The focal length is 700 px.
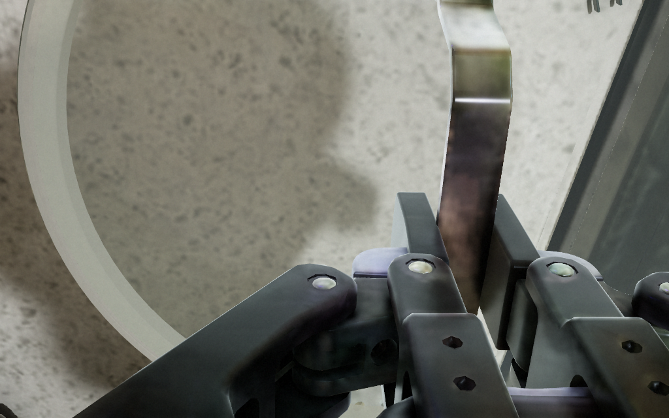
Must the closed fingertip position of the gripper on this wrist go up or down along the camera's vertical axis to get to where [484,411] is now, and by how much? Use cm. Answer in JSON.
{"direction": "down", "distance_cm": 2.1}

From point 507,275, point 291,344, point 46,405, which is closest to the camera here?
point 291,344

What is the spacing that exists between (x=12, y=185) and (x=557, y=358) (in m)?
0.408

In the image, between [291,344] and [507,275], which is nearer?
[291,344]

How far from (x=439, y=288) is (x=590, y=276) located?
2.9 cm

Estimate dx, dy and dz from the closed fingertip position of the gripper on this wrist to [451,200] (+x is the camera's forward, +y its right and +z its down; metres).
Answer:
(-0.026, -0.003, -0.006)

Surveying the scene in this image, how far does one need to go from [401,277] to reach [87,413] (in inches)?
2.27

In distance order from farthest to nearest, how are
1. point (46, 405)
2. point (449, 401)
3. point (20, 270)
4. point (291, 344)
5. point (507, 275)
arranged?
1. point (46, 405)
2. point (20, 270)
3. point (507, 275)
4. point (291, 344)
5. point (449, 401)

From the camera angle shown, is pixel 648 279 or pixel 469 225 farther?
pixel 469 225

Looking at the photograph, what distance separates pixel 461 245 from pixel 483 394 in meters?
0.067

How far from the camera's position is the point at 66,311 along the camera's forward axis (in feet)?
1.610

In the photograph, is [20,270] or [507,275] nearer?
[507,275]

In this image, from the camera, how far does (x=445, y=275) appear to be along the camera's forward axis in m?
0.126

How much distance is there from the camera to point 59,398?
53.2cm

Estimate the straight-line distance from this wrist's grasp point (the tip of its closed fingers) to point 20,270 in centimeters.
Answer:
38.6

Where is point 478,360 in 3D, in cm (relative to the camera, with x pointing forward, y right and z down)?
(9.6, 2.0, 2.1)

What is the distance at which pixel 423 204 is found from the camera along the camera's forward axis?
6.39 inches

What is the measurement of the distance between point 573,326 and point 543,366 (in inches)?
0.64

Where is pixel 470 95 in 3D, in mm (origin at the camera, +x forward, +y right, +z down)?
(140, 27, -23)

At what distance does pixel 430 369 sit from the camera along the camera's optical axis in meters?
0.094

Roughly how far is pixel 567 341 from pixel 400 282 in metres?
0.029

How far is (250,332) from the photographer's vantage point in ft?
0.354

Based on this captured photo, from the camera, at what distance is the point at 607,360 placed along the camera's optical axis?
9.7 cm

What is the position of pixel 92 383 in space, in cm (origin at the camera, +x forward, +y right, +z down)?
(52.4, -18.2, 13.1)

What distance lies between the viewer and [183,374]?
0.098 meters

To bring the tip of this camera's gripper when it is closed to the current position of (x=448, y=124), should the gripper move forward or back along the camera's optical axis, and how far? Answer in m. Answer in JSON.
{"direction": "back", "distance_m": 0.032}

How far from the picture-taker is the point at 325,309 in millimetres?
116
